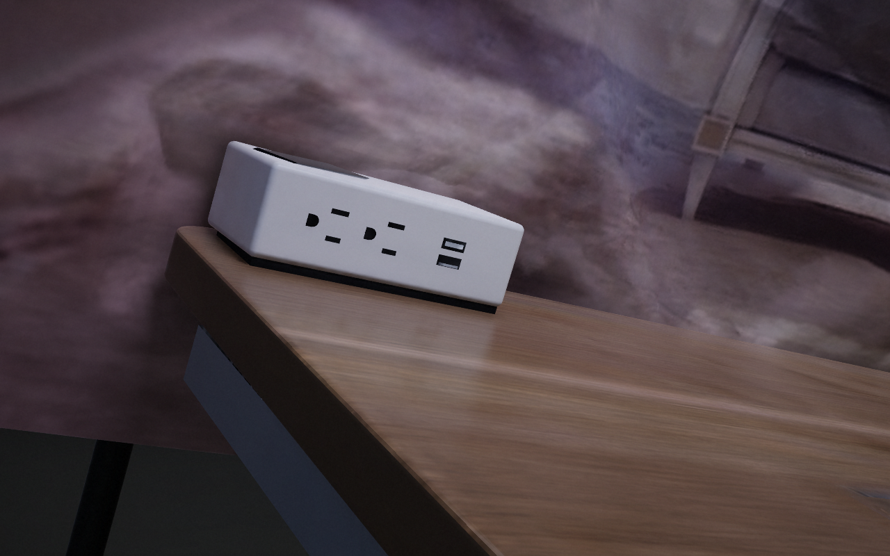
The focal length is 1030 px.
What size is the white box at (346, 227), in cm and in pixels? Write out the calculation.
True size ≈ 15.2 cm
Opposite edges: (214, 196), (512, 268)
Apparent size = √((512 − 214)² + (268 − 196)²) = 307 px
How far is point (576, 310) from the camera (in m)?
0.629
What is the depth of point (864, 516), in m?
0.366
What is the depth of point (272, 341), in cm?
36.5
